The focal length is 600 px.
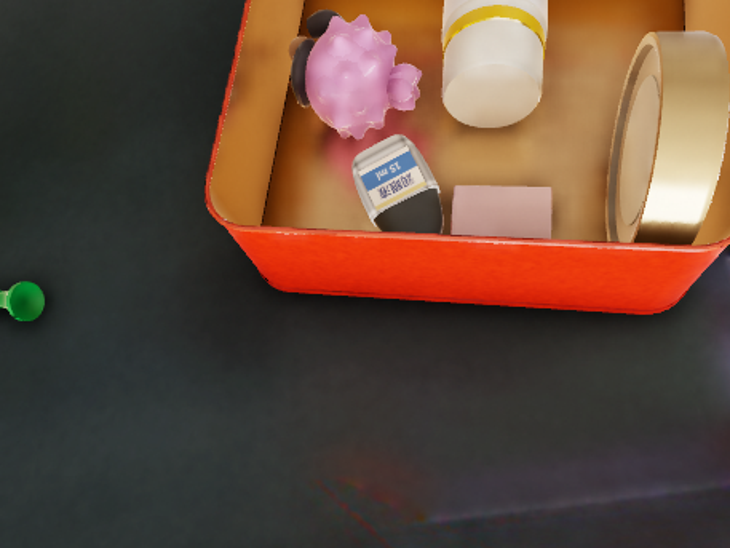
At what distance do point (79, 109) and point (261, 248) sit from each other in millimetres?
160

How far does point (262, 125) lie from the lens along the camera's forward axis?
263mm

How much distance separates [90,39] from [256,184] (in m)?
0.149

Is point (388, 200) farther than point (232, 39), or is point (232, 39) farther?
point (232, 39)

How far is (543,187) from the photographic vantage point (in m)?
0.238

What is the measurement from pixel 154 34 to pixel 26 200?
10.6cm

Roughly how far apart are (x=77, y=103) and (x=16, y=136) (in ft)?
0.113

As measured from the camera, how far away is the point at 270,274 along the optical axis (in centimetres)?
24.1

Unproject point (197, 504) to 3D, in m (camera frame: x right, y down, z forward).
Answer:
(-0.064, 0.090, 0.224)

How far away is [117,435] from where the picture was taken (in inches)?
9.50

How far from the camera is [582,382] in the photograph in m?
0.220

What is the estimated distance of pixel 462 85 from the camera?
241mm

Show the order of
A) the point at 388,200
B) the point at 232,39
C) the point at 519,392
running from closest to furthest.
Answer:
1. the point at 519,392
2. the point at 388,200
3. the point at 232,39

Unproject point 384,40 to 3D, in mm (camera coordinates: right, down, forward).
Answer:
(8, -90, 252)

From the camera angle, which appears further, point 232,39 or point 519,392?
point 232,39

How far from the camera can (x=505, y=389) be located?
0.734 ft

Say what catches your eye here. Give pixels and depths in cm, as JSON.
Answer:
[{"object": "jar lid", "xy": [662, 144], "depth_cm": 17.4}]

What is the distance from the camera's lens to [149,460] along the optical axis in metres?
0.235
